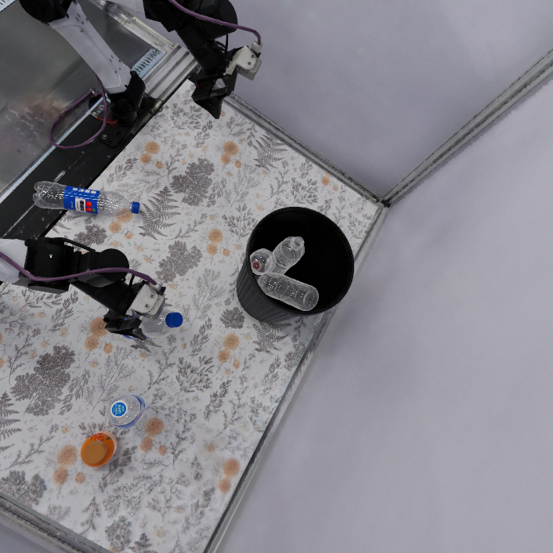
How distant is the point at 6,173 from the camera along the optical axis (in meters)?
1.00

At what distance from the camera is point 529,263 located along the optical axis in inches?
21.19

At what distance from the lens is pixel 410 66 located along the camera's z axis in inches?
36.73

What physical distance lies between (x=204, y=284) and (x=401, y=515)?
0.71 meters

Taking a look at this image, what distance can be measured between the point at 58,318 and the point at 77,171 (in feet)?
1.25

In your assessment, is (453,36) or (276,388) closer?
(453,36)

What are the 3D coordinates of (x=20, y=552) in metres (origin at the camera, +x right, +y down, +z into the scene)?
(-0.518, 0.559, 0.836)

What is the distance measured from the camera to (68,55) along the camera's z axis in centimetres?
112.7

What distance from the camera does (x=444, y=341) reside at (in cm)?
61.7

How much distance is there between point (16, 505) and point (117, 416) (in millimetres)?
366

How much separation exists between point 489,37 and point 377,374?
69.8cm

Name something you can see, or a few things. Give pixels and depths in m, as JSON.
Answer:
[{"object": "clear plastic bottle", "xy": [49, 196], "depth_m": 0.957}]

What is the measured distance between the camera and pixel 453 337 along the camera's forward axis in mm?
602

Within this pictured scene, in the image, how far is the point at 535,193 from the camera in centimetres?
61.6

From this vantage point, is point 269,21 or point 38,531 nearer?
point 38,531

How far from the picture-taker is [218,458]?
0.96 meters

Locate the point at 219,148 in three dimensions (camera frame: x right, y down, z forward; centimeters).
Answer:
(-16.6, -37.3, 118.3)

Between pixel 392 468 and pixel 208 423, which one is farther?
pixel 208 423
